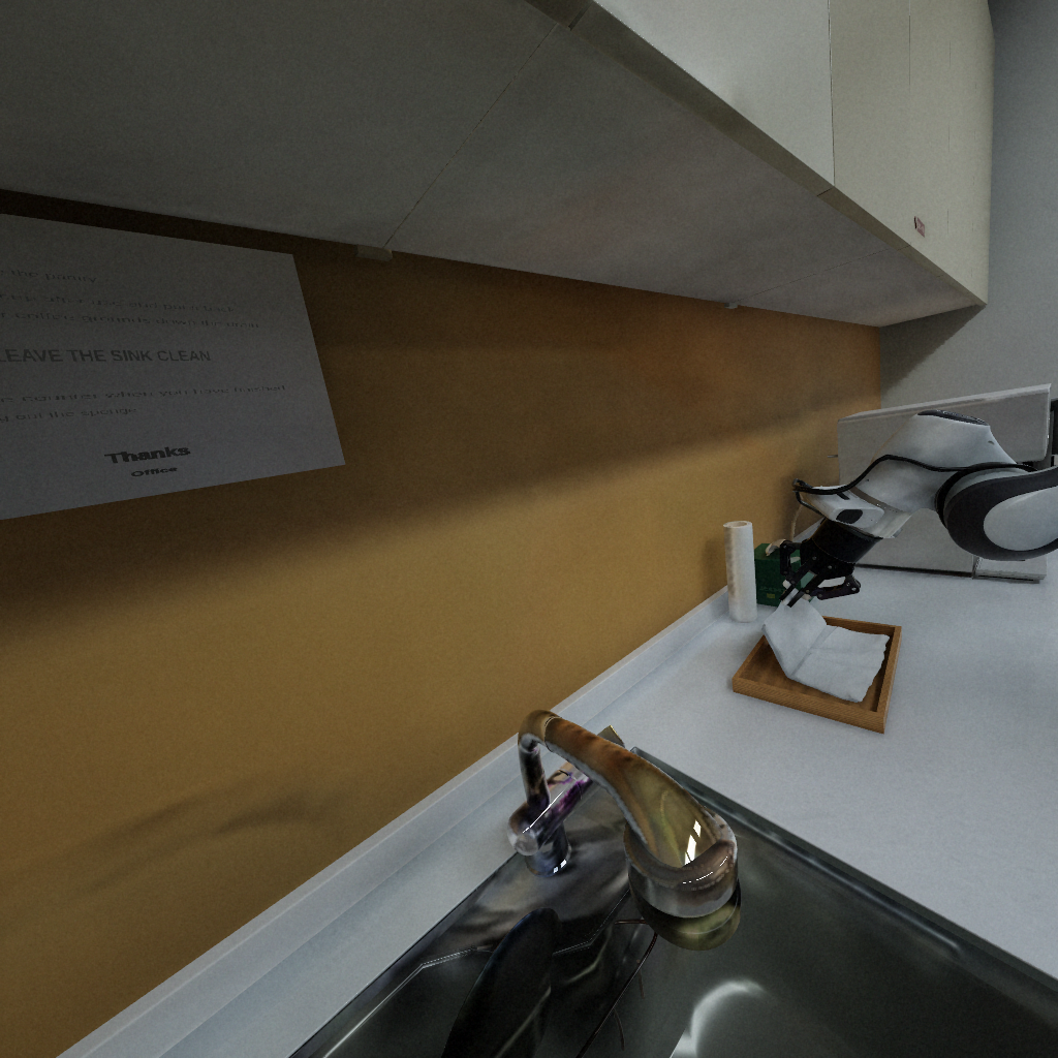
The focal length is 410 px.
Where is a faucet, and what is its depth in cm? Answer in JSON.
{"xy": [671, 874], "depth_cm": 20.4}
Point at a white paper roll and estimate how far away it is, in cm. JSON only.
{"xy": [744, 599], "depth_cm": 88.2}
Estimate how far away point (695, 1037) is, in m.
0.446
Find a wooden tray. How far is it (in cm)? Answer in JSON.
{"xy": [796, 697], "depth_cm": 61.0}
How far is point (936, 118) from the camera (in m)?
0.806
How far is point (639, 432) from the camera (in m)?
0.755
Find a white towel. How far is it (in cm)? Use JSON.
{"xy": [798, 639], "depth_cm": 71.4}
